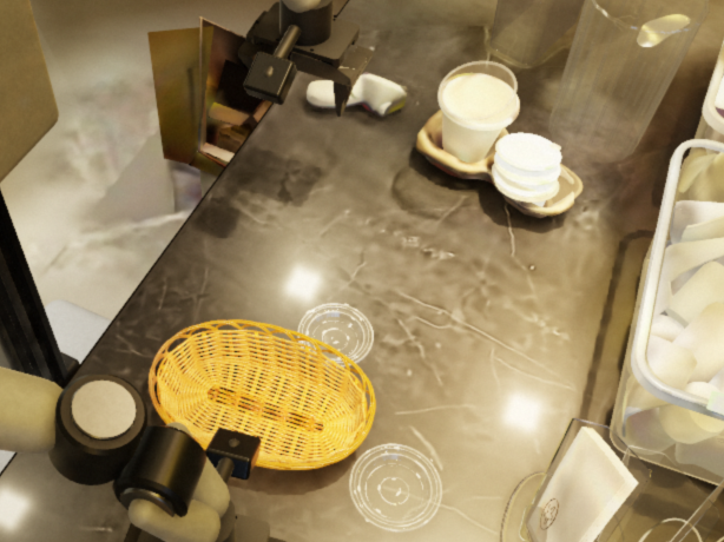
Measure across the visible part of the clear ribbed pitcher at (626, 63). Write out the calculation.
Real span: about 13.2 cm
Edge pixels: (574, 35), (669, 86)
Span in pixels = sqrt((669 - 574)^2 + (86 - 35)^2) = 108 px
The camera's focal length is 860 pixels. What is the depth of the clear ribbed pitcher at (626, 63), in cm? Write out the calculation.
Depth = focal length * real span / span in pixels = 860 * 13.2 / 108 = 105.1 cm
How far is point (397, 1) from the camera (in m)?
1.35
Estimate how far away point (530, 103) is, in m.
1.21
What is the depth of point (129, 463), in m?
0.62
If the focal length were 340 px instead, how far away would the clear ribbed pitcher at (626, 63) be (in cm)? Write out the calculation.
Depth = focal length * real span / span in pixels = 340 * 13.2 / 108 = 41.6 cm
